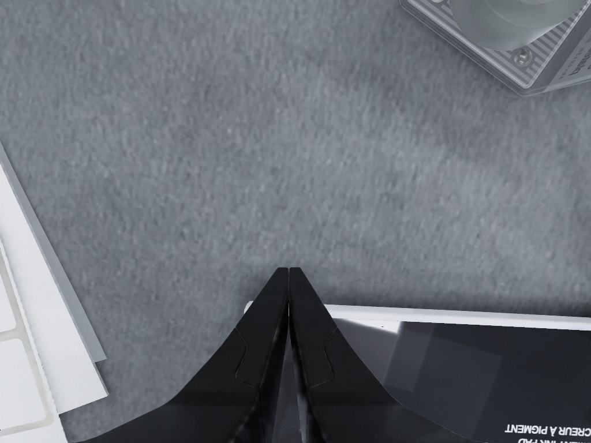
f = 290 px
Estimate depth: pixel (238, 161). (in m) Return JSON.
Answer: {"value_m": 0.15}
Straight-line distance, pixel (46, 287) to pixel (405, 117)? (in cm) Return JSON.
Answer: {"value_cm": 20}
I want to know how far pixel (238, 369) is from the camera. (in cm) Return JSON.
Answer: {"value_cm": 6}
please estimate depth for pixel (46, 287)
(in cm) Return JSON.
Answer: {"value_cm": 15}
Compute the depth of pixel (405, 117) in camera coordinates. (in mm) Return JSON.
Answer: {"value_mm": 146}
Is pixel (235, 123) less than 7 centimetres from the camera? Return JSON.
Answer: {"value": false}
